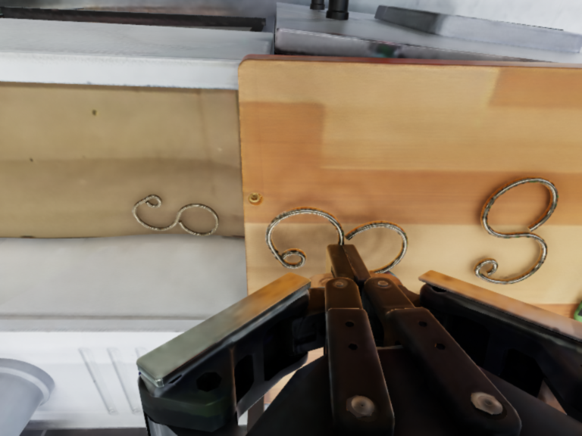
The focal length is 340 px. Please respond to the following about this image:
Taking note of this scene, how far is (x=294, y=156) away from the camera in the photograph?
0.510 ft

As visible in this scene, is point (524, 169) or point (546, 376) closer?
point (546, 376)

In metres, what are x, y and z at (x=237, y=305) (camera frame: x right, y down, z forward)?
(-0.016, 0.026, 0.103)

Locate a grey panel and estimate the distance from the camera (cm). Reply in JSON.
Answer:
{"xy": [336, 39], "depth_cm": 14.2}

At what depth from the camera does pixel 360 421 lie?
0.213 ft

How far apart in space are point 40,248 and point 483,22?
377 mm

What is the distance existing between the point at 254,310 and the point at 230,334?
0.011 m

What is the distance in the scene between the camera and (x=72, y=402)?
0.851 feet

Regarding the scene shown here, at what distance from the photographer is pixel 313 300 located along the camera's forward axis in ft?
0.404

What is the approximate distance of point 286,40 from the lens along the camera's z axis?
0.142m

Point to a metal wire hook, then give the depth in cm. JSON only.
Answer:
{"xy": [192, 205], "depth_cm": 28.5}

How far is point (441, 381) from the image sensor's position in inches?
2.98

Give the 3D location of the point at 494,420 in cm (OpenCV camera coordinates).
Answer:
(3.9, 3.9, 6.5)

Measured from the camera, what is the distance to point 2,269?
0.871 ft

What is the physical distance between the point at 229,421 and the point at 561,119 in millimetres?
175

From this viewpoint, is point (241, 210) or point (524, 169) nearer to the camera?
point (524, 169)

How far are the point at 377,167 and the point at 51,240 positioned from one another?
0.939 ft

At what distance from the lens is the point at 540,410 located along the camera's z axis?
2.94 inches

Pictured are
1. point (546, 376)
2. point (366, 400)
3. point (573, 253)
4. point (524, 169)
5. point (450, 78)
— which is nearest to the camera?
point (366, 400)
